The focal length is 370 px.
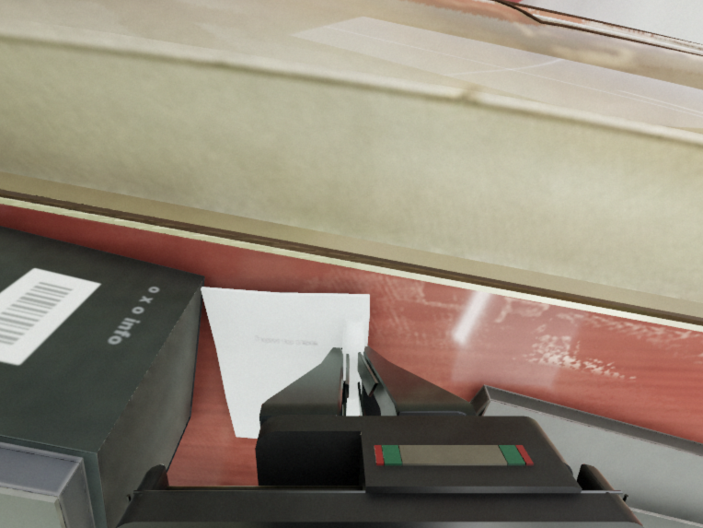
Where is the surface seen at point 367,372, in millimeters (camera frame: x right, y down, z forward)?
(5, 38, 126)

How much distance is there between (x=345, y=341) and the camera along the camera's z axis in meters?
0.15

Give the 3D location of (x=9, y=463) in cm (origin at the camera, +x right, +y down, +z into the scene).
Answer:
(-7.9, 4.6, 8.0)

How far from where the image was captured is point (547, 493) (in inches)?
2.95

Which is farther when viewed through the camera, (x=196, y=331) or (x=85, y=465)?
(x=196, y=331)

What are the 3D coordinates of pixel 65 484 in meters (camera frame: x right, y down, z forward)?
(-0.066, 0.051, 0.081)

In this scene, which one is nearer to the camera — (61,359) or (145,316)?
(61,359)

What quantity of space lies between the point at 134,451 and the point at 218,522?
0.232ft

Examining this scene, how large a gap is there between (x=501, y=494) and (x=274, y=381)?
0.13 metres

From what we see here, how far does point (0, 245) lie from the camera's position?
130 mm

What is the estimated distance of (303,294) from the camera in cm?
14.9

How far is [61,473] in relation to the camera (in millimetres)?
82

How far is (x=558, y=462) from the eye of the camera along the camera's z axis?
0.08m

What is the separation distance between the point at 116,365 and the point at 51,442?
2.5cm

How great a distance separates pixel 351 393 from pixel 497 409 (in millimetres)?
71

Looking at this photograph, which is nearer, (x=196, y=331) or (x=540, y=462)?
(x=540, y=462)

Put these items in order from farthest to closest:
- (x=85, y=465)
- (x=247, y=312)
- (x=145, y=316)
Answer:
(x=247, y=312) → (x=145, y=316) → (x=85, y=465)

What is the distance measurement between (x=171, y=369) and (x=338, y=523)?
9.6cm

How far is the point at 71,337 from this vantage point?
10.8cm

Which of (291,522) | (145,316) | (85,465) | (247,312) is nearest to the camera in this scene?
(291,522)

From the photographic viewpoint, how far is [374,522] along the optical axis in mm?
68

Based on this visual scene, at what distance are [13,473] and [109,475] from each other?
0.03 meters

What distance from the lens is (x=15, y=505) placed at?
78 mm
